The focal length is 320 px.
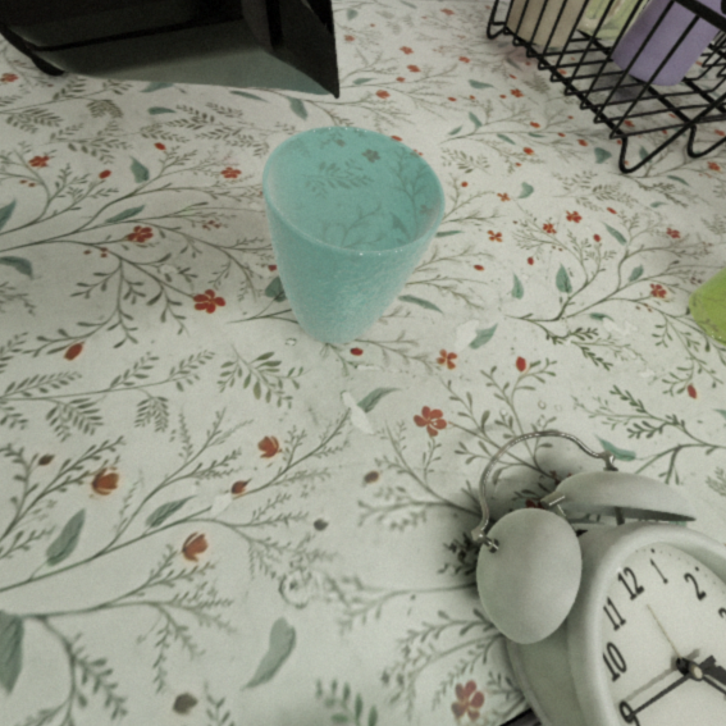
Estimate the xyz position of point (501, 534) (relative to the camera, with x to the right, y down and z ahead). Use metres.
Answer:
(0.064, 0.080, 0.158)

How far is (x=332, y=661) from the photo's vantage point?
5.93 inches

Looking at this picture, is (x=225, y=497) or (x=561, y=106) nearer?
(x=225, y=497)

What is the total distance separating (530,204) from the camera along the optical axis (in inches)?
12.18

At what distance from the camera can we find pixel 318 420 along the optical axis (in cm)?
19.2

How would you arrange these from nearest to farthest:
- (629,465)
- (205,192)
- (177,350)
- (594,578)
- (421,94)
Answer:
(594,578)
(177,350)
(629,465)
(205,192)
(421,94)

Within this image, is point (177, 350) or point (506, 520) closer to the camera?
point (506, 520)

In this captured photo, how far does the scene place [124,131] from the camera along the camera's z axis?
0.843ft

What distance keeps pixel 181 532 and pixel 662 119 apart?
66.5 cm

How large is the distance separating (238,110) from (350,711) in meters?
0.430

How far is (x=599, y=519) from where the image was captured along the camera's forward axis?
20.1cm

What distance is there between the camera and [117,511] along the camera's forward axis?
15.5cm

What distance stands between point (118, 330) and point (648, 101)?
0.663 meters

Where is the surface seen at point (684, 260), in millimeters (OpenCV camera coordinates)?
(295, -96, 314)

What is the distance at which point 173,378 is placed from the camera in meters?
0.185

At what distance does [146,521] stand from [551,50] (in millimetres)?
697

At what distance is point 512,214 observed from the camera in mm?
299
